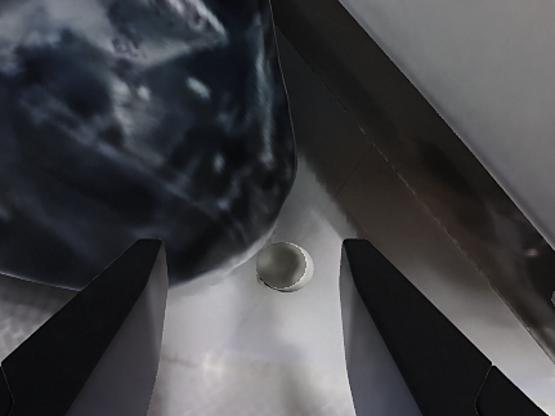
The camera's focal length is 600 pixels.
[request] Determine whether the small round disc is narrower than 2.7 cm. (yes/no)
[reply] yes
